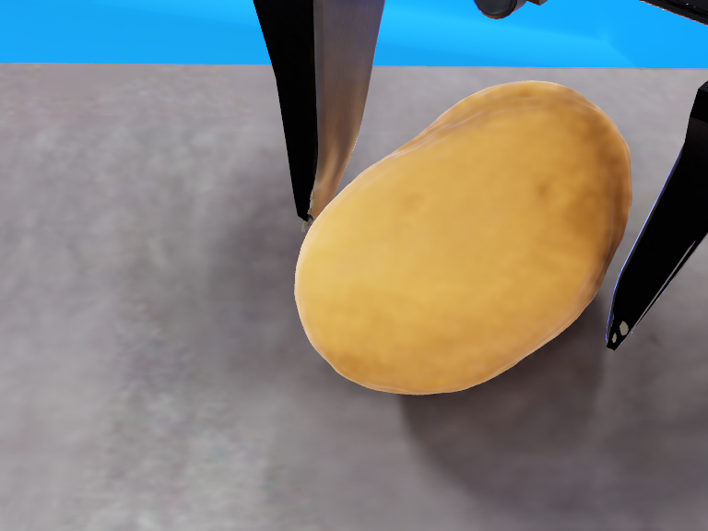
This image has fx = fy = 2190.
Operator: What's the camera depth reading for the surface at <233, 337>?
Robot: Roughly 52.1 cm.
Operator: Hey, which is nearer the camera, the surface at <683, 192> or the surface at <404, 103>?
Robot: The surface at <683, 192>.
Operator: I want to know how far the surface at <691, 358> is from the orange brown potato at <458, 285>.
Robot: Roughly 7.9 cm.
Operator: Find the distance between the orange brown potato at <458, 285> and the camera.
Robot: Roughly 45.9 cm.
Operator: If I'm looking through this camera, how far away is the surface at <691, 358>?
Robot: Roughly 51.1 cm.
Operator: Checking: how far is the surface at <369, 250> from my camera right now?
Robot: Roughly 46.3 cm.
